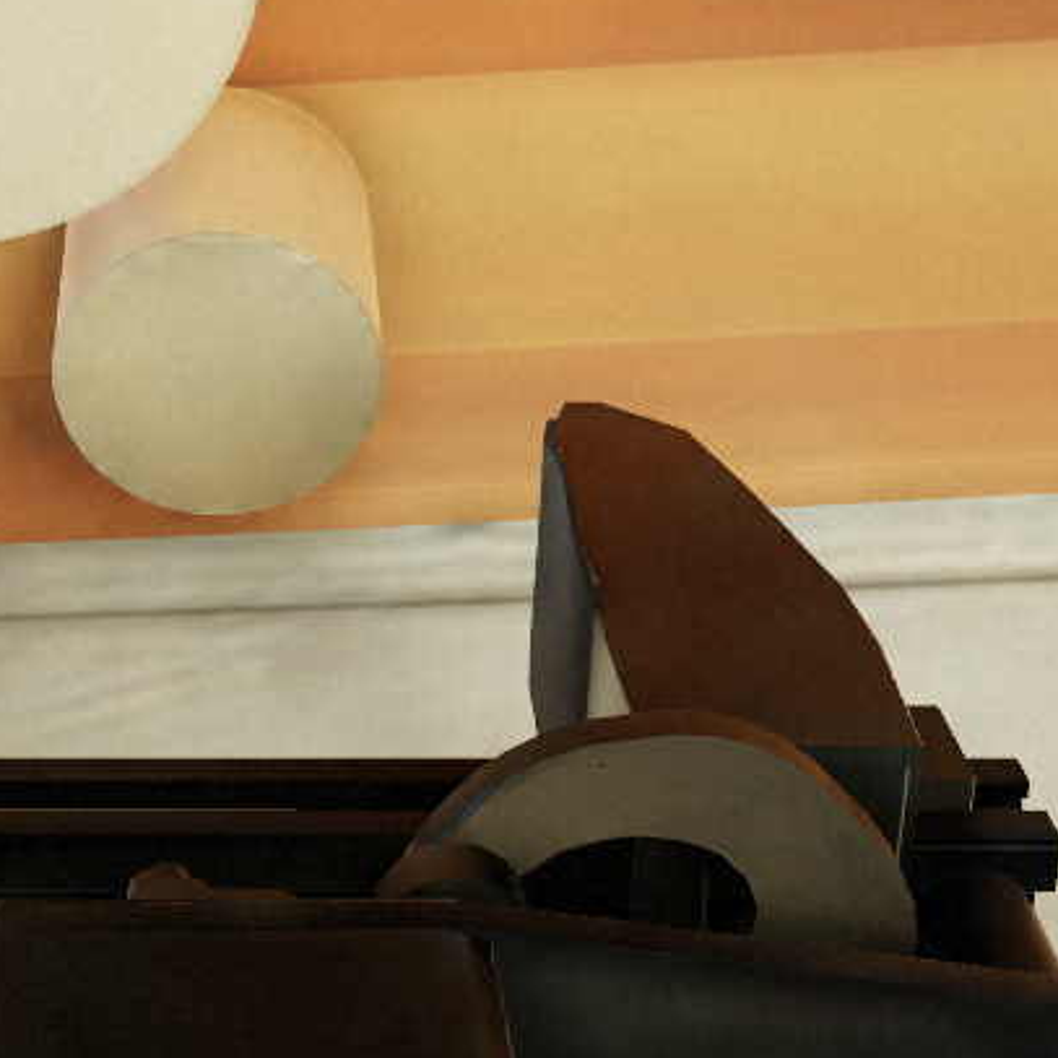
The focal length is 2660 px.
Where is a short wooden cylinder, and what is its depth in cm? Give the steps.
Location: (248, 284)
Edges: (60, 300), (376, 300)
Span in pixels = 376 - 60 = 316 px
Physical span ≈ 2.7 cm
Depth = focal length · physical span / span in pixels = 2660 · 2.7 / 316 = 22.7 cm
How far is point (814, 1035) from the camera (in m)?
0.142
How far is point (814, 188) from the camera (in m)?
0.253
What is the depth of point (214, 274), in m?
0.224
